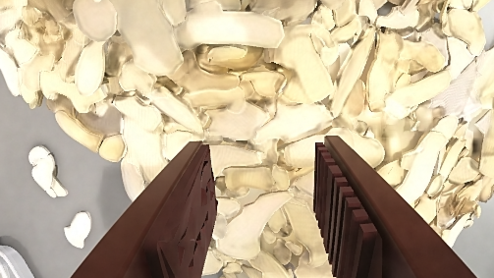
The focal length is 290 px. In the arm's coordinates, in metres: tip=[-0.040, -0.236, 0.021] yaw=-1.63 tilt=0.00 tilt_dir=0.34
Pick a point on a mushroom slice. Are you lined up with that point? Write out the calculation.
Mushroom slice: pixel (87, 62)
Going straight down, the gripper lands at: (264, 117)
Error right in the picture ≈ -0.085 m
Error up in the picture ≈ 0.039 m
Picture right, in the arm's axes = (cos(yaw), sin(yaw)) = (cos(-1.63), sin(-1.63)) = (-0.059, -0.998)
Picture up, in the arm's axes = (-sin(yaw), cos(yaw)) = (0.998, -0.059)
Move = error right * picture right + error up * picture up = -0.085 * (-0.059, -0.998) + 0.039 * (0.998, -0.059) = (0.044, 0.083) m
Target = tip + move = (-0.040, -0.236) + (0.044, 0.083) = (0.004, -0.153) m
Distance to move = sqrt(0.044^2 + 0.083^2) = 0.094 m
Lined up (within 0.02 m)? 0.094 >= 0.02, so no
